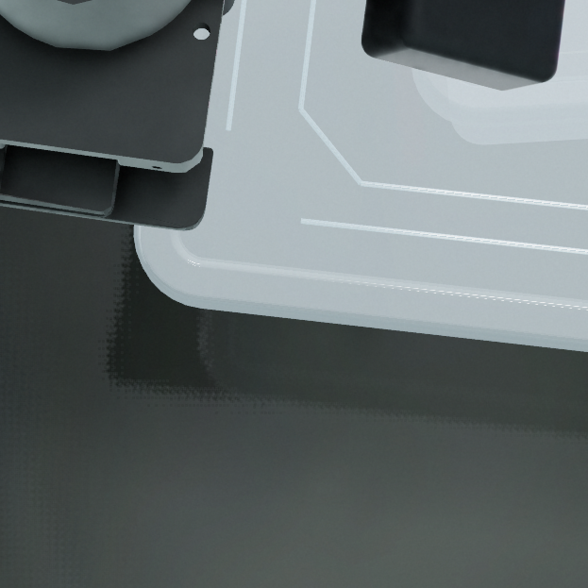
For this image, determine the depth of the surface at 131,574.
It's about 69.8 centimeters away.
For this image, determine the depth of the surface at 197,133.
It's about 50.7 centimeters away.
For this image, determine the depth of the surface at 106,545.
It's about 69.9 centimeters away.
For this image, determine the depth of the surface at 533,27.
It's about 50.7 centimeters away.
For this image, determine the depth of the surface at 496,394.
It's about 70.2 centimeters away.
